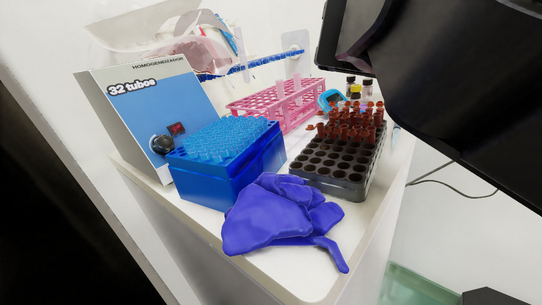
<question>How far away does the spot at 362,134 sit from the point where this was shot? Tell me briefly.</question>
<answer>I'd estimate 26.3 centimeters.</answer>
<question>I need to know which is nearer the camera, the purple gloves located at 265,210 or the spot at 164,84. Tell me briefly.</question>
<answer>The purple gloves located at 265,210, I think.</answer>
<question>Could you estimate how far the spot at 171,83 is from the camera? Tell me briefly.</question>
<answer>Around 30.8 centimeters.</answer>
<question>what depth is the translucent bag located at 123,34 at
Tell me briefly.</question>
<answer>That's 32.5 centimeters.</answer>
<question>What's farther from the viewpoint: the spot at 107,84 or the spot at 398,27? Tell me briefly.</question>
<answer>The spot at 107,84, by depth.</answer>
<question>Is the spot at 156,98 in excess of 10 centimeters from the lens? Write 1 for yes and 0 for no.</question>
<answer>1</answer>
